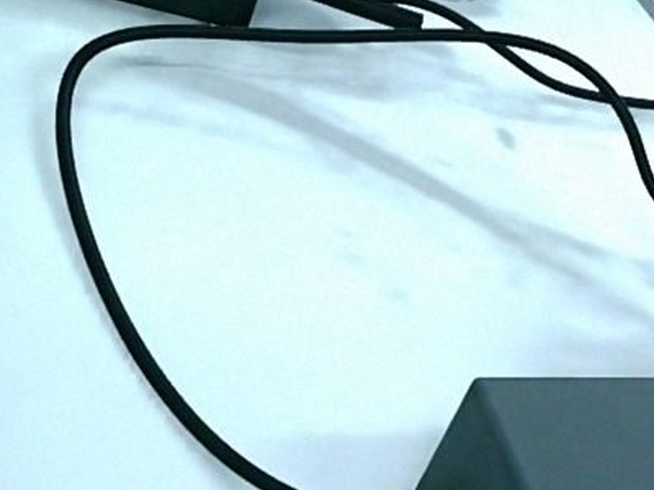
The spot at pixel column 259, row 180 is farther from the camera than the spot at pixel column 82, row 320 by 8.0 centimetres.
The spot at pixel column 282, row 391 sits 50.1 centimetres from the camera.
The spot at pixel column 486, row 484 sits 44.0 centimetres from the camera.
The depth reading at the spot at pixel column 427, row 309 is 55.3 centimetres.
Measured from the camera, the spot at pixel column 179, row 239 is 54.0 centimetres away.
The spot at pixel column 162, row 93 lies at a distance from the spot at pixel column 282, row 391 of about 14.7 centimetres.
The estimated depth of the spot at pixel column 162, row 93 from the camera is 59.8 centimetres.
